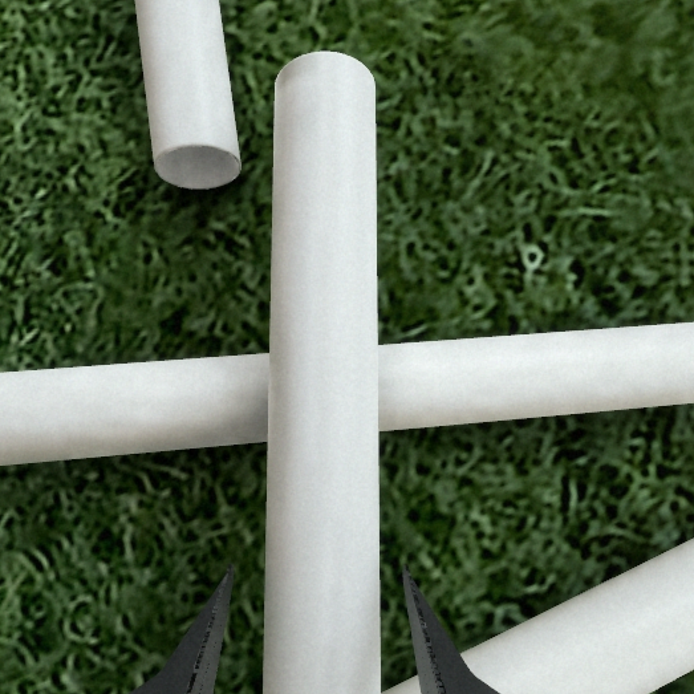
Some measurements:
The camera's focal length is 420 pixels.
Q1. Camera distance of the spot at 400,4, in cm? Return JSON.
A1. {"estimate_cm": 18.1}

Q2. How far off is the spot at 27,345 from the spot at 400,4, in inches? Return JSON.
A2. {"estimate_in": 8.0}

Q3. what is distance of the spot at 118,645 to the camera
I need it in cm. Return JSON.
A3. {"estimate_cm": 13.9}

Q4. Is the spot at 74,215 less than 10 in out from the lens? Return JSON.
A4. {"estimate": true}

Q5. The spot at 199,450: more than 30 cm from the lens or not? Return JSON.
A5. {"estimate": false}

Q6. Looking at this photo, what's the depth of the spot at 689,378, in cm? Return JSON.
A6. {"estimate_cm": 14.6}

